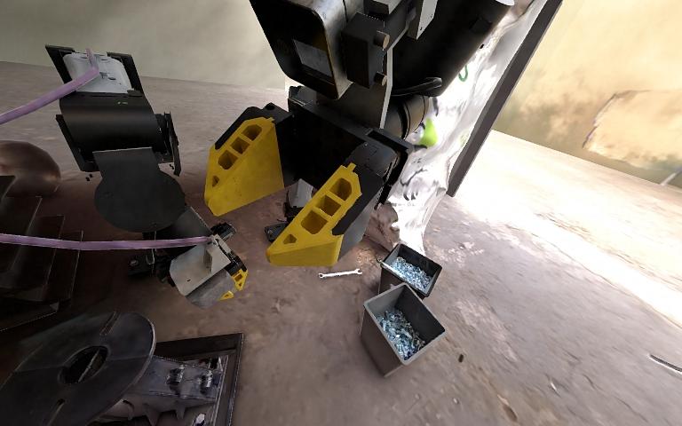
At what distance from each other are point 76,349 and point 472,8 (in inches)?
18.49

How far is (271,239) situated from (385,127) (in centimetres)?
60.7

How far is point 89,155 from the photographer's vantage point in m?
0.213

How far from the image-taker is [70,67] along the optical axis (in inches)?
11.60

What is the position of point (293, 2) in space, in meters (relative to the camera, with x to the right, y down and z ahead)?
(-0.017, -0.074, 0.074)

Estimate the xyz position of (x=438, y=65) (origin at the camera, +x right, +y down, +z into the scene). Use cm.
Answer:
(6.5, -9.9, 14.3)

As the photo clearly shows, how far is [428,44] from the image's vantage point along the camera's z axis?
136 millimetres

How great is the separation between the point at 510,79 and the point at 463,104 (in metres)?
0.615

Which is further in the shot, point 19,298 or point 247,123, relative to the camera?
point 19,298

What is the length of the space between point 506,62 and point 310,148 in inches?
23.48

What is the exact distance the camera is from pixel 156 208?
0.187 metres

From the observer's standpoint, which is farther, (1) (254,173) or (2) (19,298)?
(2) (19,298)

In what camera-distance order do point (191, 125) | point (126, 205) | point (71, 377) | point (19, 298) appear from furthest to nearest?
point (191, 125), point (19, 298), point (71, 377), point (126, 205)

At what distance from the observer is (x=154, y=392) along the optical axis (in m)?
0.265

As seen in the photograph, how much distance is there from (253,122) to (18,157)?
101.6cm

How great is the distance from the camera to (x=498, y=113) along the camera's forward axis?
93.5 centimetres

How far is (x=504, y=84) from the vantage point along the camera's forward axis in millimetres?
897

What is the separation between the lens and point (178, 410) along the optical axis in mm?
296

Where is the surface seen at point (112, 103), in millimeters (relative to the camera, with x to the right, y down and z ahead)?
(-236, -113, 220)

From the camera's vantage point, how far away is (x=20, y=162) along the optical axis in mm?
622

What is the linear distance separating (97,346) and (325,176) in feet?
1.087

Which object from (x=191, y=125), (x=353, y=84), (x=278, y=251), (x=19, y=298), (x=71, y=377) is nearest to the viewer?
(x=278, y=251)

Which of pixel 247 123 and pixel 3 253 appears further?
pixel 3 253
